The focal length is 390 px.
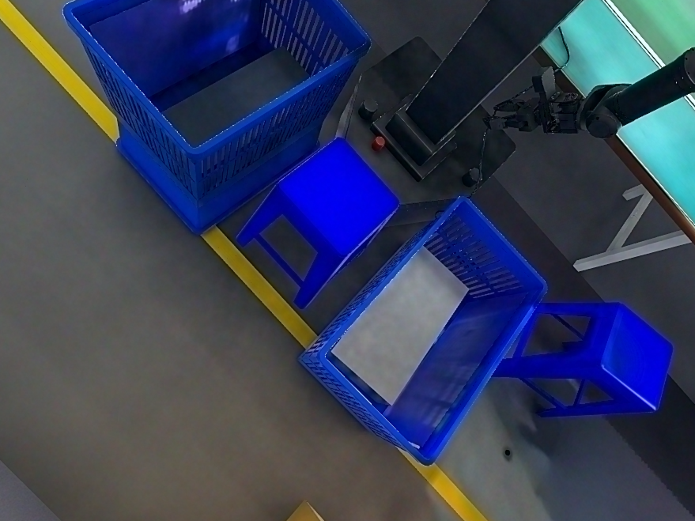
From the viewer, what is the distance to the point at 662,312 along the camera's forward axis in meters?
2.006

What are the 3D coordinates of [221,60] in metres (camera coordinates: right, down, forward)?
(-0.427, -0.675, 1.333)

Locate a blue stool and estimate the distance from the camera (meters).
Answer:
(635, 386), 1.201 meters

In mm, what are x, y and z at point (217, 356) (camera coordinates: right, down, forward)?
(-425, 316, 1257)

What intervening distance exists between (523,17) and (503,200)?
105.7 cm

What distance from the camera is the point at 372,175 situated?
3.536ft

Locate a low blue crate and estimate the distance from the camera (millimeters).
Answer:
(296, 156), 1475 millimeters

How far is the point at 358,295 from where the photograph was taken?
140.4cm

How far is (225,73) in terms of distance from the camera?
1.333 meters

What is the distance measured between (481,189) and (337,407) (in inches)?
45.46

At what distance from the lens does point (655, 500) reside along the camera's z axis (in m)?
1.695

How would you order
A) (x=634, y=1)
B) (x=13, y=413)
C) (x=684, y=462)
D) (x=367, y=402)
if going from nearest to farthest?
1. (x=367, y=402)
2. (x=13, y=413)
3. (x=634, y=1)
4. (x=684, y=462)

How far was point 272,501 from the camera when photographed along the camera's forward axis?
120.1 centimetres

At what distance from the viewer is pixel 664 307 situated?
2018mm

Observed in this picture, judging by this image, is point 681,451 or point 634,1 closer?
point 634,1

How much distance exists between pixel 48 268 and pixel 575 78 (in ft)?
5.281

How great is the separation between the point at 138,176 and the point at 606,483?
2.189m

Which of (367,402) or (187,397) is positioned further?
(187,397)

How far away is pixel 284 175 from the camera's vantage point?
1497 millimetres
